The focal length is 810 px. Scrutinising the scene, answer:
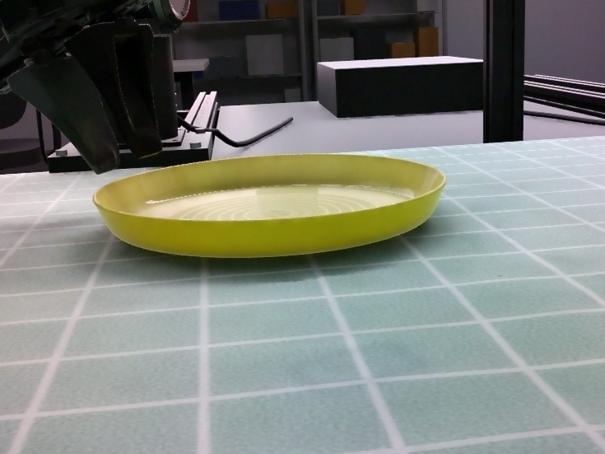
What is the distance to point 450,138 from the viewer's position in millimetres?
890

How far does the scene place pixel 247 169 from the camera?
51.3 centimetres

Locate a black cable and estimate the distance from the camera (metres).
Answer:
(263,134), 0.966 metres

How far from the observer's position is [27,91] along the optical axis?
45.4 centimetres

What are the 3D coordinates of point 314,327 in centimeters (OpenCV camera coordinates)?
(0.4, 3.4, 27.6)

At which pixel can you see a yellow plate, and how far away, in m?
[216, 211], 0.447 m

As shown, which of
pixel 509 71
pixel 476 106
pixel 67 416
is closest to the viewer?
pixel 67 416

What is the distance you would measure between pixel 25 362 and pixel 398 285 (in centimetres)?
14.0

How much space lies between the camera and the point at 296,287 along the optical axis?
320mm

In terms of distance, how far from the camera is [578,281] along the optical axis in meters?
0.310

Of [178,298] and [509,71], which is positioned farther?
[509,71]

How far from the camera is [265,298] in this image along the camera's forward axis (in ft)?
1.011

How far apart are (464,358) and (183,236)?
0.494 feet

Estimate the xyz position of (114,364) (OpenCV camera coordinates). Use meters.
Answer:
(-0.059, 0.043, 0.254)

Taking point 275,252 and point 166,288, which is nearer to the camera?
point 166,288

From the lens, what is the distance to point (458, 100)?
1.155m

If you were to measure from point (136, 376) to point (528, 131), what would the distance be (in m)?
0.757

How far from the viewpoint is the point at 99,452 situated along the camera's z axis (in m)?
0.201

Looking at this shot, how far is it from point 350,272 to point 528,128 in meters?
0.664
